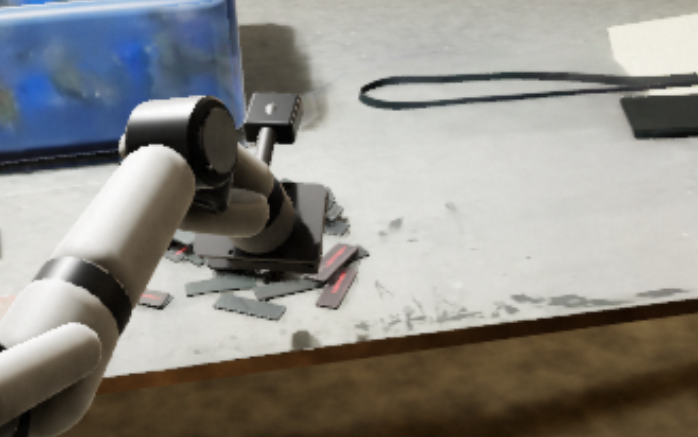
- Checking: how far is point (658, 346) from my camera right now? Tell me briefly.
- I'd estimate 2.42 meters.
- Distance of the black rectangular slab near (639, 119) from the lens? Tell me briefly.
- The camera is 1.56 meters from the black rectangular slab near (639, 119).
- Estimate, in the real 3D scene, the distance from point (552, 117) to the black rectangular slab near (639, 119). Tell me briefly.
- I get 0.10 meters.
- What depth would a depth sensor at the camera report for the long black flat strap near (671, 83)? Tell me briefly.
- About 1.65 meters from the camera.
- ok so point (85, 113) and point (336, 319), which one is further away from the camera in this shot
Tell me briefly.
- The farther one is point (85, 113).
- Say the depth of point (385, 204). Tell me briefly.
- Maybe 1.44 meters.
